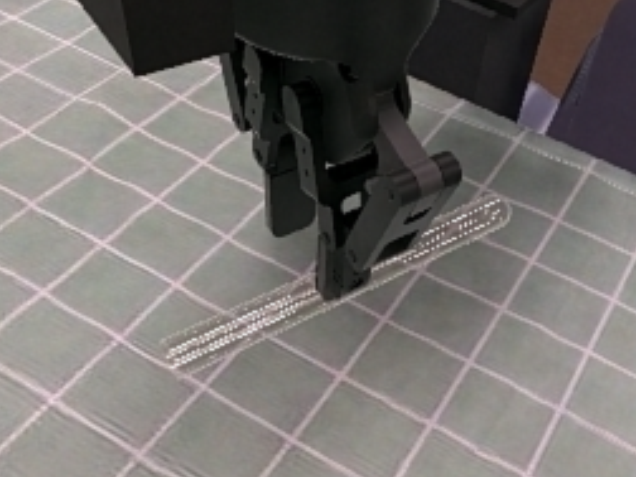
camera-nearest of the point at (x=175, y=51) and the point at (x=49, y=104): the point at (x=175, y=51)
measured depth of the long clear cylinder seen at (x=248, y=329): 339 mm
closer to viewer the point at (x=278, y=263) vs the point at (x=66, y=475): the point at (x=66, y=475)
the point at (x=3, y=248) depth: 392 mm
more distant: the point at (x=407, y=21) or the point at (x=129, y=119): the point at (x=129, y=119)
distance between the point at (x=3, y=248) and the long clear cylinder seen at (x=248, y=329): 139 mm
